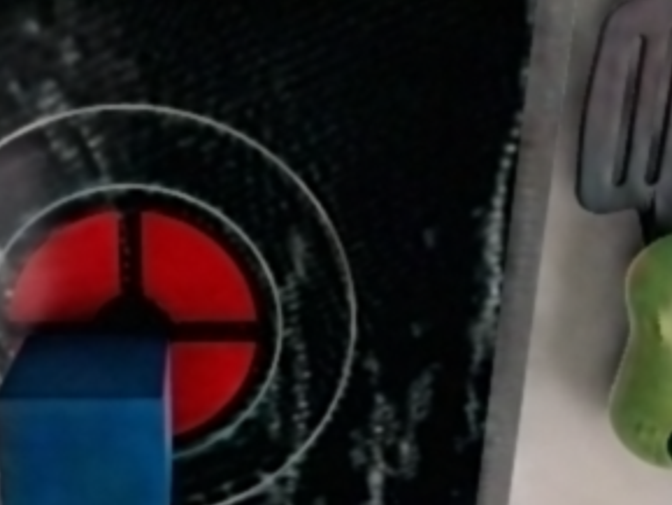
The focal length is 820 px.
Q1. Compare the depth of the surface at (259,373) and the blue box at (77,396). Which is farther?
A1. the surface at (259,373)

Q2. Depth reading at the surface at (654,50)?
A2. 16.1 cm

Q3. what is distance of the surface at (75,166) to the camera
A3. 15.2 cm

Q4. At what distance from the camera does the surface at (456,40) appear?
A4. 15.7 cm

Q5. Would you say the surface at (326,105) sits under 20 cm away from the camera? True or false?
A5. true

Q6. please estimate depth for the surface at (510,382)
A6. 17.9 cm

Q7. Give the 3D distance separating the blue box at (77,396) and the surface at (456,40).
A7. 9.3 cm

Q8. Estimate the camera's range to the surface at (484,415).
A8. 18.1 cm

